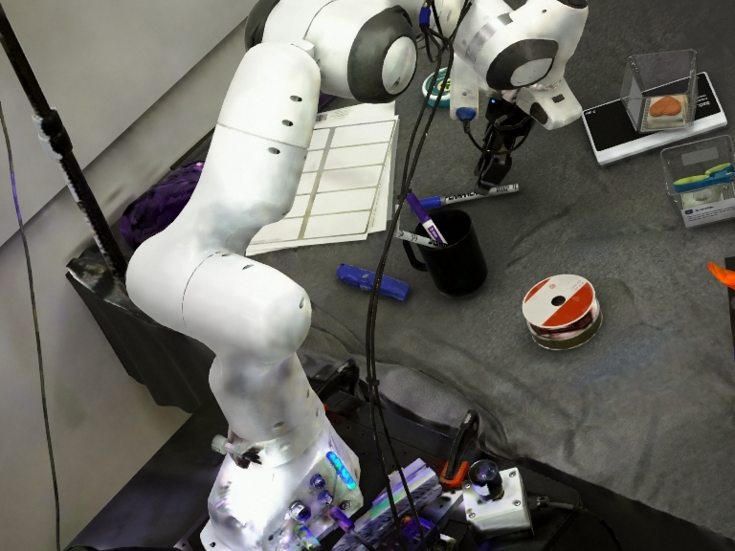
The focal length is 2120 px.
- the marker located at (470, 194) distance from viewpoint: 3.1 m
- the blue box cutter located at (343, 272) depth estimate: 3.0 m
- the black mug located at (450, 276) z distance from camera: 2.9 m
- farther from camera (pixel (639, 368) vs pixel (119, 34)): pixel (119, 34)
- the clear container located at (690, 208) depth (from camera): 2.9 m
